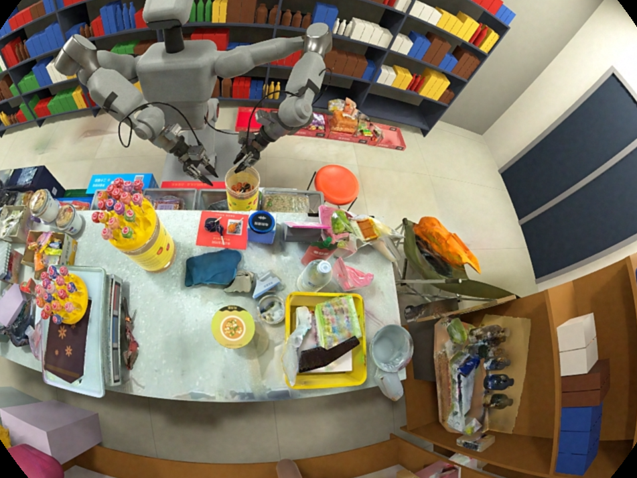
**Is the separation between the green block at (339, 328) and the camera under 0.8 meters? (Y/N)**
Y

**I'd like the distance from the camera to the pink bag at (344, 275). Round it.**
About 0.72 meters

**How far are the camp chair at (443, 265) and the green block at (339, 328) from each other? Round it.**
About 1.23 meters

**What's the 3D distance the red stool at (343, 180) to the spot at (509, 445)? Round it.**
About 1.80 meters

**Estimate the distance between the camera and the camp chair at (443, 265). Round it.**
About 1.59 meters

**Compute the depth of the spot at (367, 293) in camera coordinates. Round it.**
About 0.82 meters

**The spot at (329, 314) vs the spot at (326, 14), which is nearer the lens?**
The spot at (329, 314)

